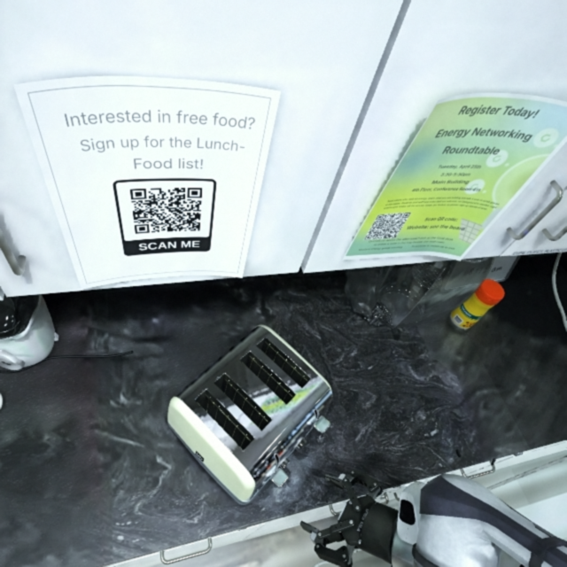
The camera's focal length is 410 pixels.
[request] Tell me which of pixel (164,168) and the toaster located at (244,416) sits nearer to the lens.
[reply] pixel (164,168)
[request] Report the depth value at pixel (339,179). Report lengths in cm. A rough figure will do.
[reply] roughly 49 centimetres
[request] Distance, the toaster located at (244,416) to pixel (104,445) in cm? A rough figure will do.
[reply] roughly 33 centimetres
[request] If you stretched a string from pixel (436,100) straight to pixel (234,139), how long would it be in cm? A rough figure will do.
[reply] roughly 22 centimetres
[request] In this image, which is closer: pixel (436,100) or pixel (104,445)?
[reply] pixel (436,100)
